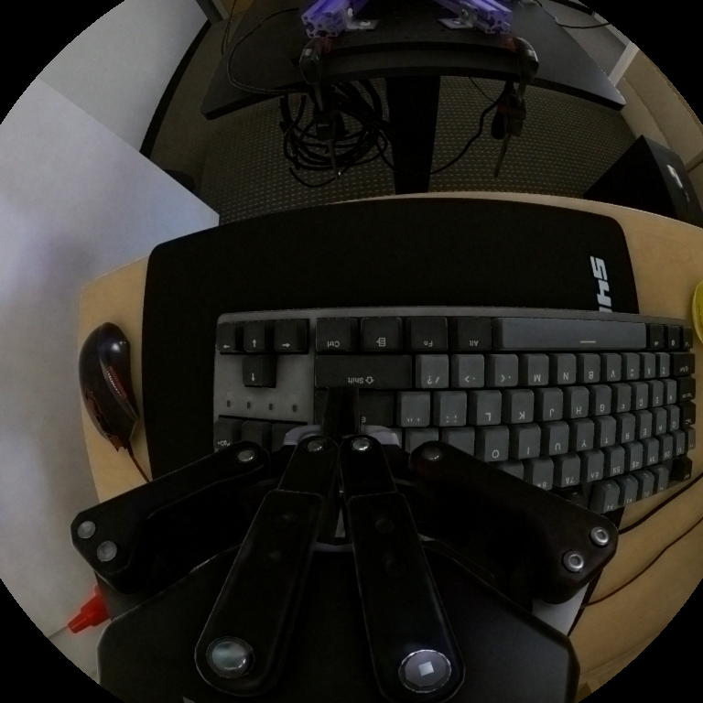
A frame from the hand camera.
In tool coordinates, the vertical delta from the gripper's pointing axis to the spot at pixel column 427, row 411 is 0.010 metres down.
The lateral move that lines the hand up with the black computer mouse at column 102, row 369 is 0.203 metres left.
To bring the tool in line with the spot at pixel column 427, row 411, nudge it right.
